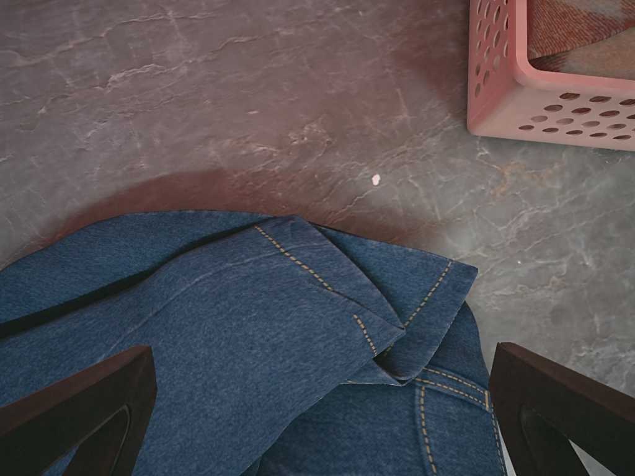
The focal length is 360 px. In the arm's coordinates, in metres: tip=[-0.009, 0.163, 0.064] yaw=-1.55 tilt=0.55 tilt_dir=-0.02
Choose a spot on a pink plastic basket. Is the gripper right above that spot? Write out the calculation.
Pink plastic basket: at (493, 90)
Where the gripper would land: (313, 333)
Offset right in the picture ≈ 0.104 m
Offset up in the picture ≈ 0.137 m
Picture right, in the arm's axes = (cos(yaw), sin(yaw)) = (cos(-1.55), sin(-1.55)) = (0.021, -1.000)
Picture up, in the arm's axes = (-sin(yaw), cos(yaw)) = (1.000, 0.021)
Move = offset right × picture right + offset up × picture up = 0.104 × (0.021, -1.000) + 0.137 × (1.000, 0.021) = (0.139, -0.101) m
Target = tip + move = (-0.009, 0.163) + (0.139, -0.101) = (0.130, 0.062) m
Distance to move = √(0.139² + (-0.101)²) = 0.172 m
Lined up (within 0.02 m)? 0.172 ≥ 0.02, so no
